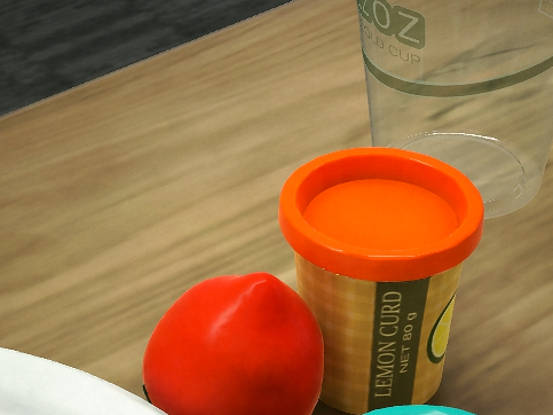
estimated 3D distance, the red round toy at pixel (249, 362) to the spot at pixel (74, 149): 16.5 cm.
the spot at pixel (436, 190)–the spot at pixel (289, 384) distance: 6.9 cm.
viewer distance to the red round toy at pixel (249, 362): 41.0 cm.
estimated depth of the spot at pixel (434, 282): 42.7 cm.
nearest to cam (the spot at pixel (74, 149)|the spot at pixel (436, 190)): The spot at pixel (436, 190).
the spot at pixel (300, 6) camera distance: 64.0 cm.
the spot at pixel (394, 307) depth estimate: 42.7 cm.
Distance (the spot at pixel (434, 282), the spot at pixel (394, 307)): 1.2 cm.
